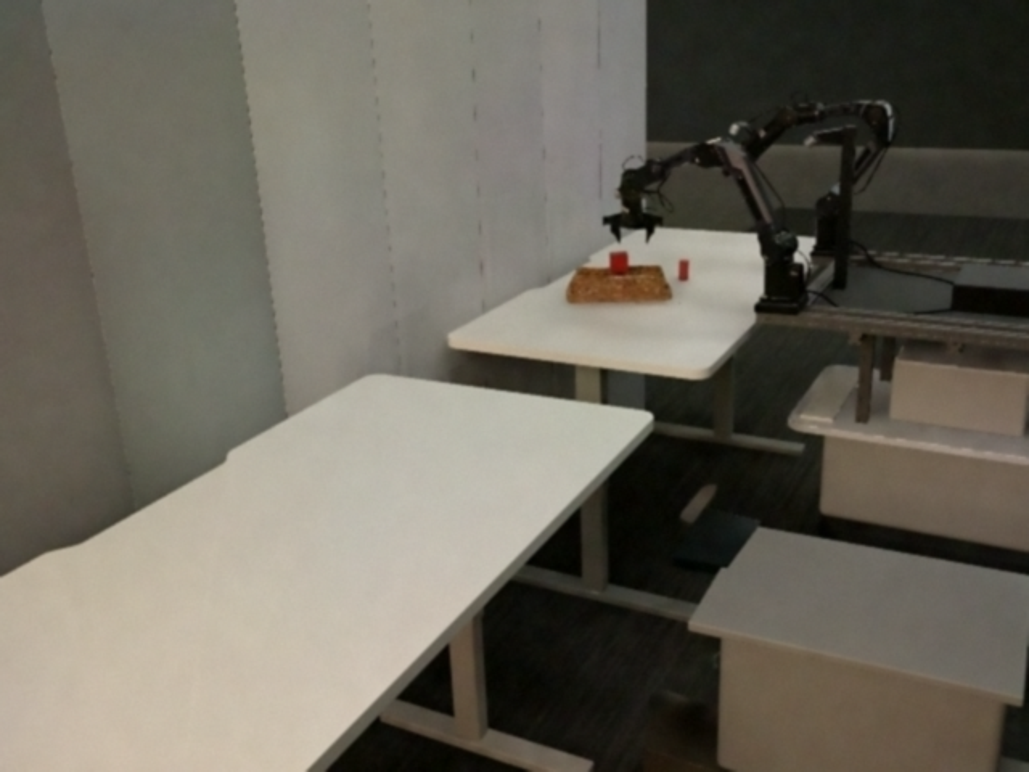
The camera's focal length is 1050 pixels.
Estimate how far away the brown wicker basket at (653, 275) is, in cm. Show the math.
Actual size ≈ 27.6 cm
Edges: (567, 286), (667, 282)
Apparent size = √((667 − 567)² + (286 − 282)²) = 100 px
Depth = focal length × actual size ÷ apparent size = 1050 × 27.6 ÷ 100 = 289.8 cm
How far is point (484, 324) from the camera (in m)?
2.78
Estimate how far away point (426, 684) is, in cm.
255.8
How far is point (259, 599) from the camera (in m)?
1.51
